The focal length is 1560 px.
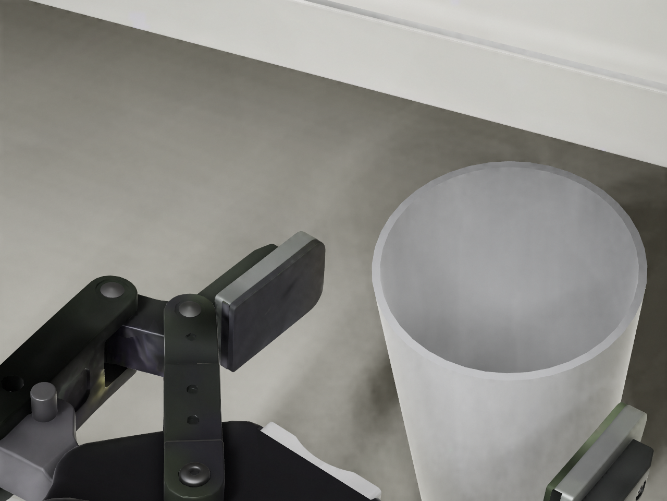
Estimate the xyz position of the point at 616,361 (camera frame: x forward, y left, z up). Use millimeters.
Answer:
(368, -67, -26)

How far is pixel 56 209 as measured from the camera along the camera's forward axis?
54.9 centimetres

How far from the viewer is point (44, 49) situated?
600 millimetres

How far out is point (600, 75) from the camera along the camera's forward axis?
21.0cm

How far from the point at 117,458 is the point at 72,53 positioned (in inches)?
11.85

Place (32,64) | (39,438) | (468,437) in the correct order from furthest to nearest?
(32,64)
(468,437)
(39,438)

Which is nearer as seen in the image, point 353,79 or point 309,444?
point 353,79

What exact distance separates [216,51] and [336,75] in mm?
364

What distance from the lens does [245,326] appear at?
375 millimetres

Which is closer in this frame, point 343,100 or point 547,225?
point 547,225

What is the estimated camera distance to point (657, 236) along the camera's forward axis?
51.7 cm

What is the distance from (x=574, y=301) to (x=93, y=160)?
21.3cm

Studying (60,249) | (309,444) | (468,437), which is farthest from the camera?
(60,249)

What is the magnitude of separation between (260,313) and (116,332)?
36 millimetres

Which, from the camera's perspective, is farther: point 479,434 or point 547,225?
point 547,225

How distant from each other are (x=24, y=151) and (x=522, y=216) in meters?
0.23

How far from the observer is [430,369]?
363mm

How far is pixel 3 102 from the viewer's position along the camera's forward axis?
1.918 feet

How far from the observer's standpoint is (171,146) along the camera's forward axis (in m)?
0.56

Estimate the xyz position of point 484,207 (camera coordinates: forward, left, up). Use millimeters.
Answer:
(404, -39, 11)

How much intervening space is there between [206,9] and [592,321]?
21.2cm

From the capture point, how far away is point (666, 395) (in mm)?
480

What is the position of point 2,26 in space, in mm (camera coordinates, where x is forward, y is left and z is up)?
(610, 130, 88)
